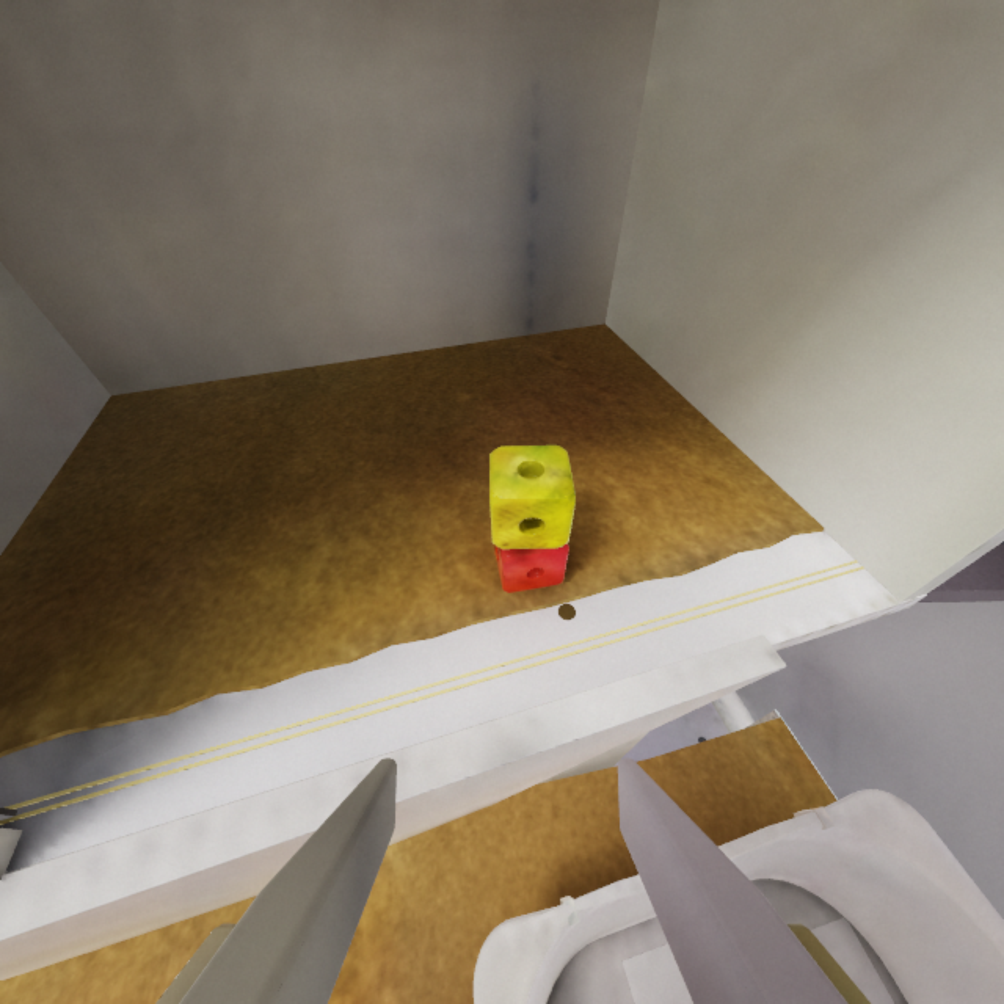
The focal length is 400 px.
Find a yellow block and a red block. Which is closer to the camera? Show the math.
Yellow block: pixel (540, 513), depth ≈ 17.4 cm
Red block: pixel (535, 562), depth ≈ 19.8 cm
Compare the depths: 17.4 < 19.8
Answer: yellow block
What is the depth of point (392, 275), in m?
0.353
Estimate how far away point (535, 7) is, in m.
0.266
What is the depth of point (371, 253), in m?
0.337
